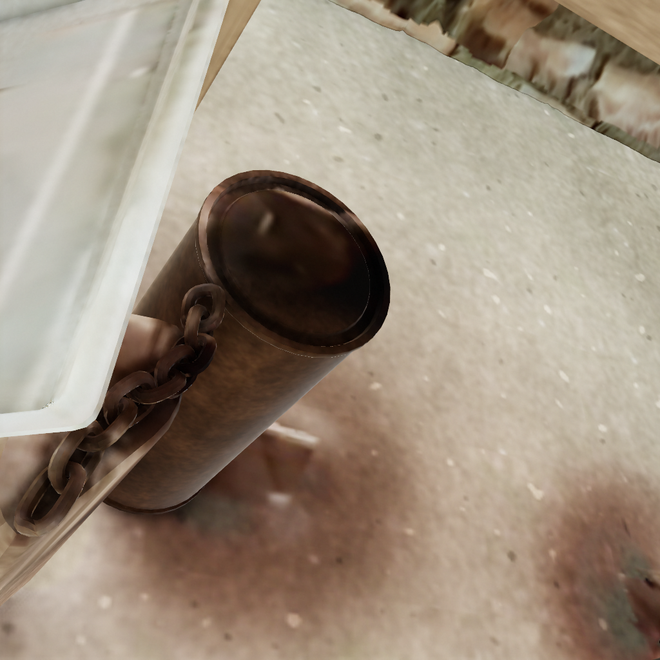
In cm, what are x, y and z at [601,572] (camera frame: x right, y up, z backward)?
(21.5, -19.1, -71.8)

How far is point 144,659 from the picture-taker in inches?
19.91

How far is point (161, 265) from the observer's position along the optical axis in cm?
64.6

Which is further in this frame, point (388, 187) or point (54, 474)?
point (388, 187)

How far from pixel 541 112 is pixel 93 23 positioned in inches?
29.83

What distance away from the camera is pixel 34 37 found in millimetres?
358

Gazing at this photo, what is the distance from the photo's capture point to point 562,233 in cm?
92.3

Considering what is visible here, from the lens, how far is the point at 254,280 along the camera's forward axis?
39.8cm

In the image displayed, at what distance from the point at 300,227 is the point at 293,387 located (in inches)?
2.97

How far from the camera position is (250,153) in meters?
0.75

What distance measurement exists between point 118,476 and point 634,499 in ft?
1.83

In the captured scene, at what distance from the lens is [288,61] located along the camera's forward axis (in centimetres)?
83.4

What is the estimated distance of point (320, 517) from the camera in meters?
0.61

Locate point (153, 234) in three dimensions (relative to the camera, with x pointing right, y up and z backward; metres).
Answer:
(-0.049, 0.026, -0.252)

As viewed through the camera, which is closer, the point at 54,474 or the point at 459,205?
the point at 54,474

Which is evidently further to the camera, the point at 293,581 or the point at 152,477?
the point at 293,581

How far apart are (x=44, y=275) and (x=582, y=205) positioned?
0.79 metres

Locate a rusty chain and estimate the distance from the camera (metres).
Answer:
(167, 385), 0.341 metres
